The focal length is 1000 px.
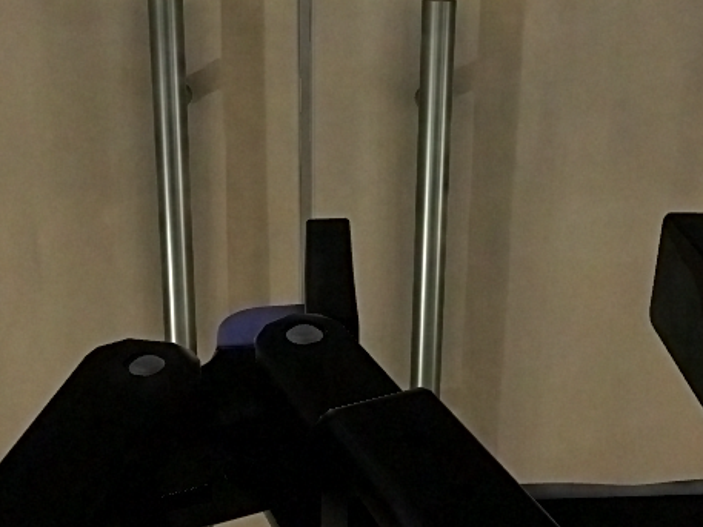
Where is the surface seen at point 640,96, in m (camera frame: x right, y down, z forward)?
(0.108, -0.062, 0.371)

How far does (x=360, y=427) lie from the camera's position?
98 millimetres

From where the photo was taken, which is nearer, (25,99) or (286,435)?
(286,435)

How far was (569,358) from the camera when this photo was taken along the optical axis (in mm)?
403

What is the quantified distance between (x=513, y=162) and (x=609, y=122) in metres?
0.039

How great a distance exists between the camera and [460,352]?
401 millimetres

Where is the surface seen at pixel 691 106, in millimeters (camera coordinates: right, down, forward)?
(127, -59, 373)

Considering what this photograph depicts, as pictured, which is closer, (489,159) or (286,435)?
(286,435)

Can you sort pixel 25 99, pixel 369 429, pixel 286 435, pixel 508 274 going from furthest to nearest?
pixel 508 274
pixel 25 99
pixel 286 435
pixel 369 429

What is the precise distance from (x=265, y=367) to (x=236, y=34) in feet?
0.849

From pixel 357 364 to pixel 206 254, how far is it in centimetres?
27.4

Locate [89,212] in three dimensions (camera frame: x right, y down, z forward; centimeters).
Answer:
(-9.8, -1.9, 37.6)

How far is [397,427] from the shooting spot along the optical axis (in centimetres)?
9.8

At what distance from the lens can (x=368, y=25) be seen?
0.359m

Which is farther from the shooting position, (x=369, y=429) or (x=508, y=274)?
(x=508, y=274)

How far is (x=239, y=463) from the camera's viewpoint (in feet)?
0.402

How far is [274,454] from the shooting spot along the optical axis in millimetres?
121

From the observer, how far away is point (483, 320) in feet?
1.302

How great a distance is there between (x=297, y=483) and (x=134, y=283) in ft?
0.894

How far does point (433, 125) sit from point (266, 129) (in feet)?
0.216

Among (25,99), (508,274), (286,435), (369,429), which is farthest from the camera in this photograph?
(508,274)

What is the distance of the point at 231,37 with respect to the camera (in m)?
0.358

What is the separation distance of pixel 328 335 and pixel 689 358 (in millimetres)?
65
